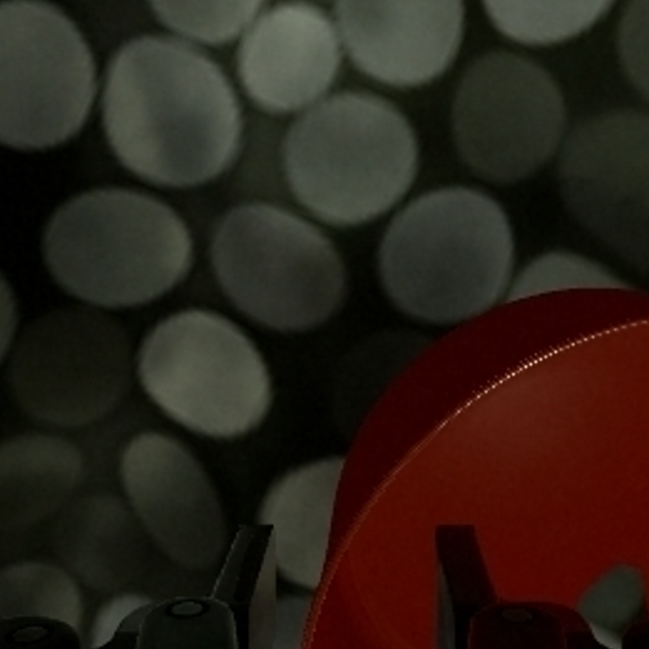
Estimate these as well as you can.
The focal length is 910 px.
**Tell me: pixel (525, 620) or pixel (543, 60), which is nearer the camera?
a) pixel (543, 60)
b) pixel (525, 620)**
b) pixel (525, 620)

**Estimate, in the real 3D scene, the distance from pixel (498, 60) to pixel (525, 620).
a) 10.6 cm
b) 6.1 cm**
a) 10.6 cm

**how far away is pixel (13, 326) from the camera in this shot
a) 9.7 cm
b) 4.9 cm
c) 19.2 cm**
c) 19.2 cm

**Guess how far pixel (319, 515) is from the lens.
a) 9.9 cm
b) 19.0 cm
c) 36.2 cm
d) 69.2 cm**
b) 19.0 cm

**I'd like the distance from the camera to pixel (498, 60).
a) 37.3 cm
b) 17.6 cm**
b) 17.6 cm

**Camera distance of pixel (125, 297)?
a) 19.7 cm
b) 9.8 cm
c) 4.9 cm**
a) 19.7 cm

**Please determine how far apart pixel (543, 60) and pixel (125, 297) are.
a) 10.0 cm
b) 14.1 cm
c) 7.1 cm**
a) 10.0 cm

